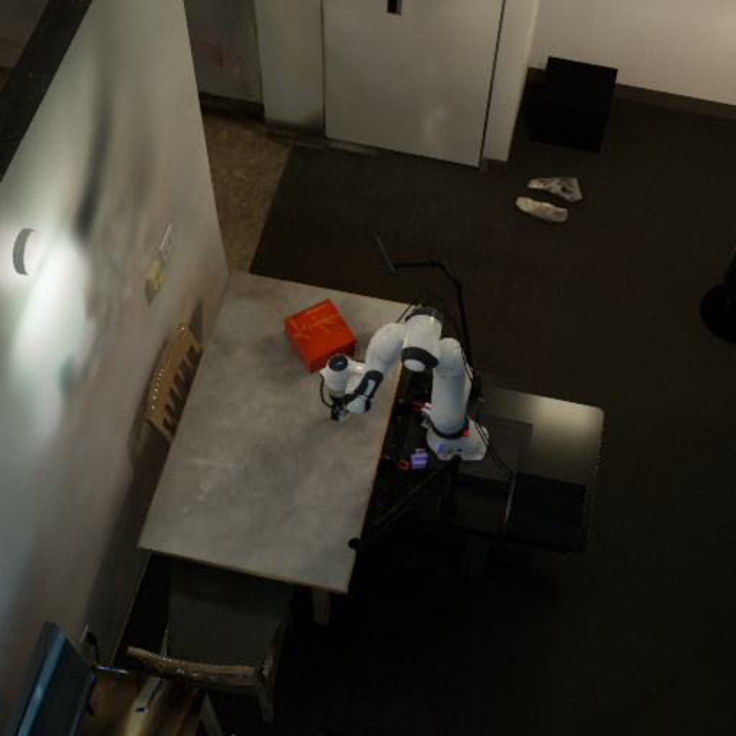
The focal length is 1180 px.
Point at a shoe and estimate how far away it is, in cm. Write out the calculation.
Position in the image: (545, 212)
Endpoints: (516, 203), (567, 216)
Span in pixels = sqrt((567 - 516)**2 + (216 - 203)**2) = 53 px
Real span ~ 25.7 cm
Distance = focal length * real span / span in pixels = 1180 * 25.7 / 53 = 572.2 cm
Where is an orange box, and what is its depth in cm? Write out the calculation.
Position in the image: (328, 332)
Endpoints: (295, 349), (346, 324)
Span in pixels = sqrt((346 - 295)**2 + (349 - 324)**2) = 57 px
Real span ~ 21.5 cm
Distance = focal length * real span / span in pixels = 1180 * 21.5 / 57 = 445.1 cm
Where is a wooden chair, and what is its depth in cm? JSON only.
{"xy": [180, 350], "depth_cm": 445.8}
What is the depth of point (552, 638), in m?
4.785
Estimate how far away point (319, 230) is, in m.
5.786
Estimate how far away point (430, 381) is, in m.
4.534
